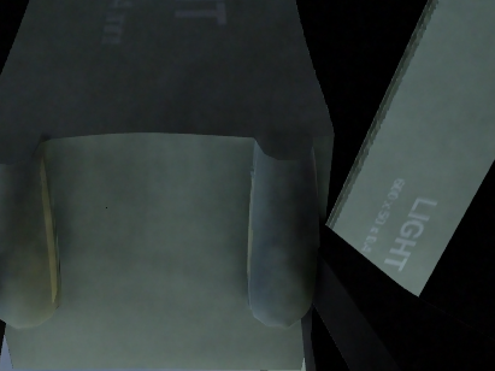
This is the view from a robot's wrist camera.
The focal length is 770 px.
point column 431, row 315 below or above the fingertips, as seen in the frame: Below.
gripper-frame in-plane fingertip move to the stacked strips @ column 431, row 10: 9 cm right; 2 cm down.
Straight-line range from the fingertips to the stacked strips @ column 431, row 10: 19 cm.
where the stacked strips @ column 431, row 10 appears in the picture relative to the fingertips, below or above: Above.
